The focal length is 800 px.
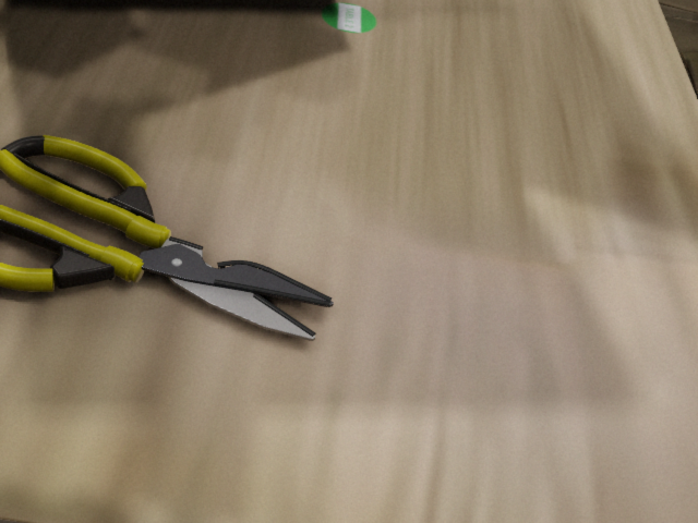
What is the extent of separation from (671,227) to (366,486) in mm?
287

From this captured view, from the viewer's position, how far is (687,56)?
1.69 meters

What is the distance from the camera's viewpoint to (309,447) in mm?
363

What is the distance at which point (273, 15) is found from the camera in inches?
24.03

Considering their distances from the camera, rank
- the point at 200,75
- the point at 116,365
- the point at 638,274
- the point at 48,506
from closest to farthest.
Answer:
1. the point at 48,506
2. the point at 116,365
3. the point at 638,274
4. the point at 200,75

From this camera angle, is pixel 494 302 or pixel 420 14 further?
pixel 420 14

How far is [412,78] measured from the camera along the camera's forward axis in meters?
0.58

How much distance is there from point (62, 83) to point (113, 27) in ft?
0.25

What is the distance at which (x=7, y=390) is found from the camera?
0.36 meters

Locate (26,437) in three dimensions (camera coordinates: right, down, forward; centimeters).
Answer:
(-13.8, 7.5, 34.2)

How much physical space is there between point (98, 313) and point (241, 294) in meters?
0.07

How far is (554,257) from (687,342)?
88 millimetres

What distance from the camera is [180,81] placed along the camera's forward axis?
534 millimetres

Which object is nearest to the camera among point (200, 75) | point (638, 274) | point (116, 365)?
point (116, 365)

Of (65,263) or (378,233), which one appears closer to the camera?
(65,263)

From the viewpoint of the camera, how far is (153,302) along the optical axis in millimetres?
403

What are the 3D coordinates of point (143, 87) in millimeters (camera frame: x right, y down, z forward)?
(-134, -114, 522)

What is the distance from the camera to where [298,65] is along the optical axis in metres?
0.57

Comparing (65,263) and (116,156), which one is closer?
(65,263)

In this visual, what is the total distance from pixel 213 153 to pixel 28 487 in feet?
0.76

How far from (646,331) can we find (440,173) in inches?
6.26

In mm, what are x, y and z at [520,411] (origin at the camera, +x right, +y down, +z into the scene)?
(85, 75, 397)

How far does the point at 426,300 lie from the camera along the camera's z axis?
437 millimetres
